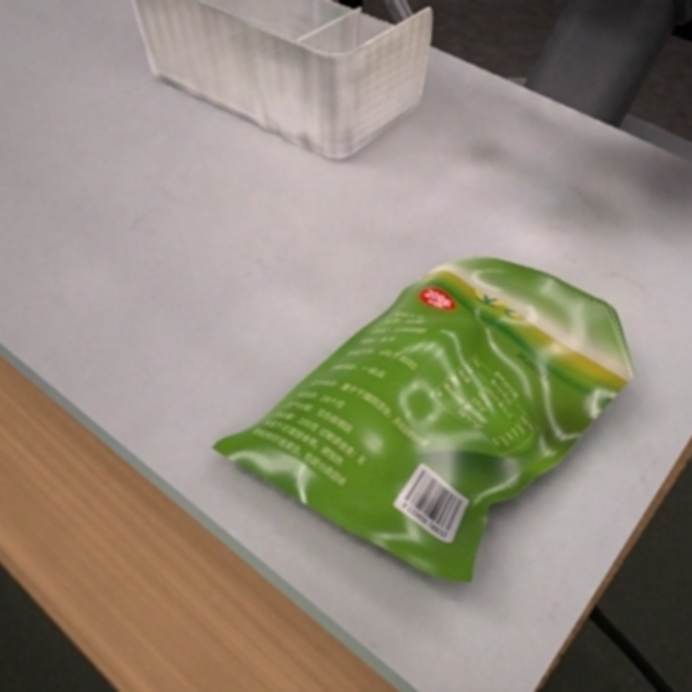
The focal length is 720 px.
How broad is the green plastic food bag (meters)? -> Something like 0.133 meters.
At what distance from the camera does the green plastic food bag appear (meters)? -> Its depth is about 0.364 meters.
